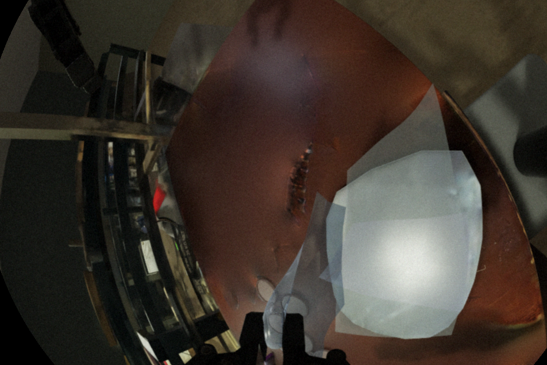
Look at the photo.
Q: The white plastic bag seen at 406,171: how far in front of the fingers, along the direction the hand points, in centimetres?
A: 9.4 centimetres.
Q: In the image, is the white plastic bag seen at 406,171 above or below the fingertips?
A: Above.
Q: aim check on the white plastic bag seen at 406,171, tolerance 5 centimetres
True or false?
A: False.
